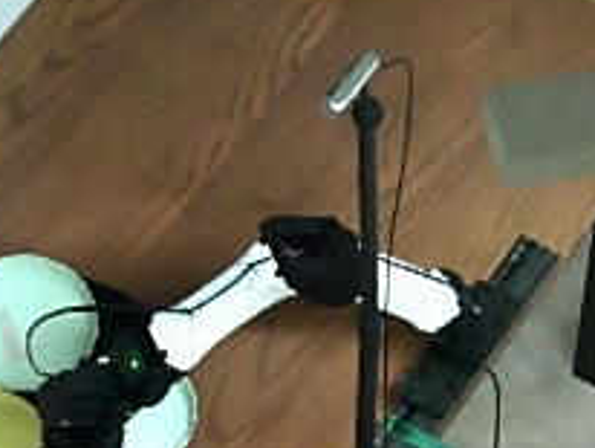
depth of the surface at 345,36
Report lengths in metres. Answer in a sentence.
From the lens, the surface at 345,36 is about 5.44 m away.

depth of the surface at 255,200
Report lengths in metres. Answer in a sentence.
From the lens, the surface at 255,200 is about 5.29 m away.

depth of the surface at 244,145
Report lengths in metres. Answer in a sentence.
From the lens, the surface at 244,145 is about 5.34 m away.

